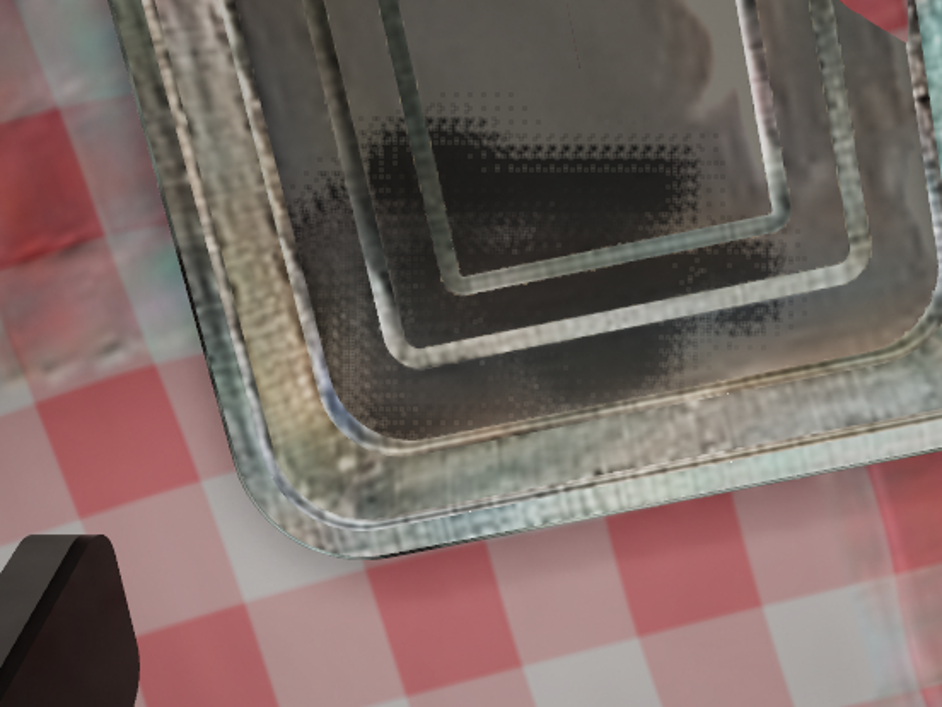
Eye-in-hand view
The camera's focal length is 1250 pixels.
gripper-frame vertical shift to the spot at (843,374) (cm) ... 5.8 down
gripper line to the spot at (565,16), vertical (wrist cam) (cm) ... 1.5 up
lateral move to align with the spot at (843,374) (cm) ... 6.2 right
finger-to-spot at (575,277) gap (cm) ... 15.2
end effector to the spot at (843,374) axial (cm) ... 13.9
